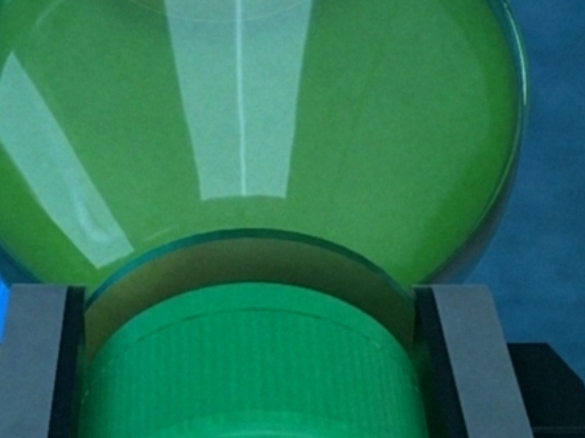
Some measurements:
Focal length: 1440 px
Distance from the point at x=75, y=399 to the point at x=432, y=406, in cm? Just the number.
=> 2.9
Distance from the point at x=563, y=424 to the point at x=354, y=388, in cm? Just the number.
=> 2.0
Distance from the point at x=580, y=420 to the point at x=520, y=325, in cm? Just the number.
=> 41.5
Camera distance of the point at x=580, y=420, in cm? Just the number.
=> 12.1
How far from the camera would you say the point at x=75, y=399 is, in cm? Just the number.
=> 11.7
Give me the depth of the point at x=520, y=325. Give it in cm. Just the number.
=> 53.1
